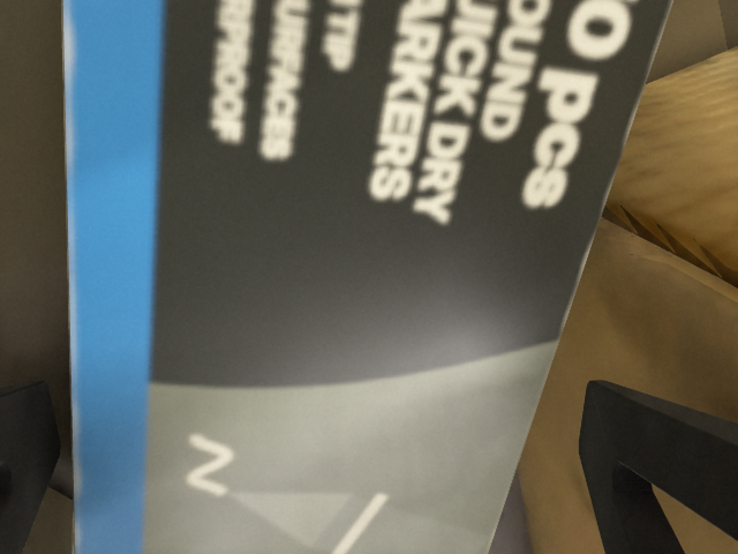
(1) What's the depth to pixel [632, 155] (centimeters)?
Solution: Around 12.8 centimeters.
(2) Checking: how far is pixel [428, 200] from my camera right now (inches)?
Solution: Pixel [428, 200] sits about 3.7 inches away.
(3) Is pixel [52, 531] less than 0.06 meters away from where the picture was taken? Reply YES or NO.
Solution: NO
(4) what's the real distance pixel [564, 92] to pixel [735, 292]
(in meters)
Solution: Best guess: 0.035 meters.
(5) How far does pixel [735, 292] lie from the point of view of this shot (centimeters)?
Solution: About 8.7 centimeters from the camera.
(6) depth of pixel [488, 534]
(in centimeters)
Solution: I'd say 13.2 centimeters.
